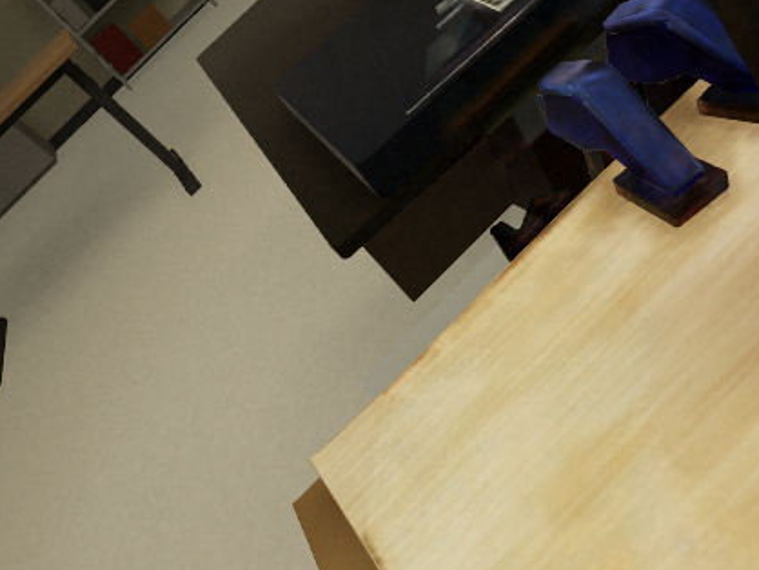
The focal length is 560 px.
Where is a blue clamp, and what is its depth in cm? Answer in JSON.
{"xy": [620, 126], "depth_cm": 19.8}
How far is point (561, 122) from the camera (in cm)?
23.5
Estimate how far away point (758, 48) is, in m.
0.111
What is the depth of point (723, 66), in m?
0.206
